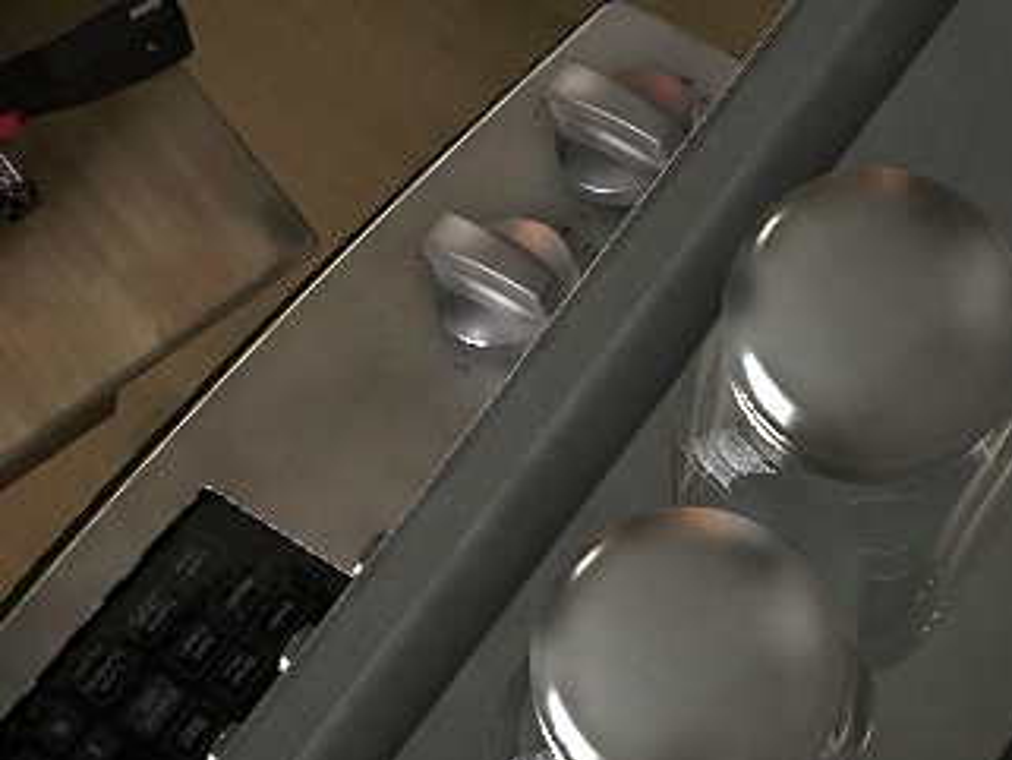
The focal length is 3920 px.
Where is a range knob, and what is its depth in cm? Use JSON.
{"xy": [502, 307], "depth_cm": 135.3}
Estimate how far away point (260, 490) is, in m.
1.369
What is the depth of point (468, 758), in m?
0.534
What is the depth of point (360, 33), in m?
2.367
